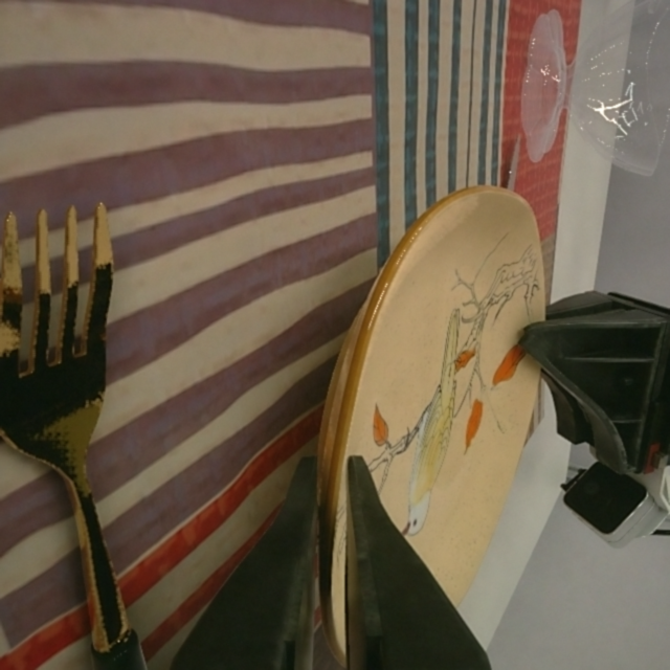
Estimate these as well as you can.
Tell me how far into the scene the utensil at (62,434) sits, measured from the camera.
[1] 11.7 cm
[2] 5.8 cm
1
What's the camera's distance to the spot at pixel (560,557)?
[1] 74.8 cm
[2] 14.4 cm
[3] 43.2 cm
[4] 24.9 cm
1
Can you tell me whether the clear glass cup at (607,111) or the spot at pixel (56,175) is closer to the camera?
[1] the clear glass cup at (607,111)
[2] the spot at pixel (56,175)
2
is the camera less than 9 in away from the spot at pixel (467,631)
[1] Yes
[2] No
1
